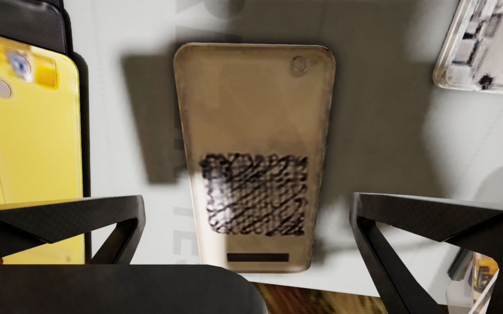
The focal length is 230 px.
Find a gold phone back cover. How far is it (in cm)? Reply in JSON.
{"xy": [230, 142], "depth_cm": 11.6}
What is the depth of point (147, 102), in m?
0.113
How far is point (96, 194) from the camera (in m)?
0.136
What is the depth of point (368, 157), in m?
0.123
